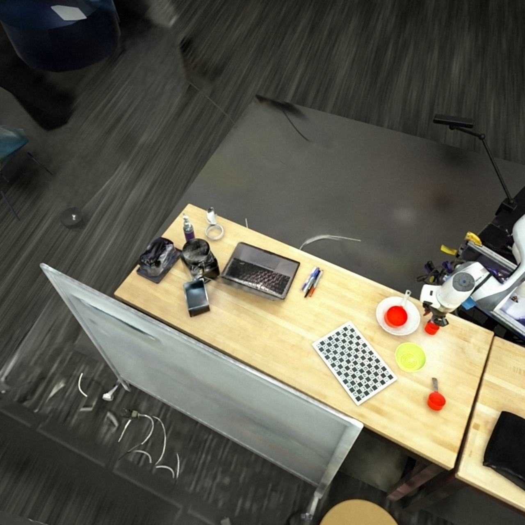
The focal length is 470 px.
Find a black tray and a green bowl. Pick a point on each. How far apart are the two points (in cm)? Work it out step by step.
Black tray: at (190, 288), depth ≈ 206.7 cm
Green bowl: at (406, 354), depth ≈ 188.3 cm
Offset in the image plane ≈ 93.1 cm
Depth offset = 206.7 − 188.3 = 18.4 cm
Straight-line distance = √(offset in the image plane² + depth offset²) = √(93.1² + 18.4²) = 94.9 cm
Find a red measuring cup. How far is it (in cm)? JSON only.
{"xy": [396, 321], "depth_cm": 195.8}
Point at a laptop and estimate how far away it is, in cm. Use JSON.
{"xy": [277, 277], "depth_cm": 209.5}
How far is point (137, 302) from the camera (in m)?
2.06
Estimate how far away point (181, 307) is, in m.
2.04
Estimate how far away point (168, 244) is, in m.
2.11
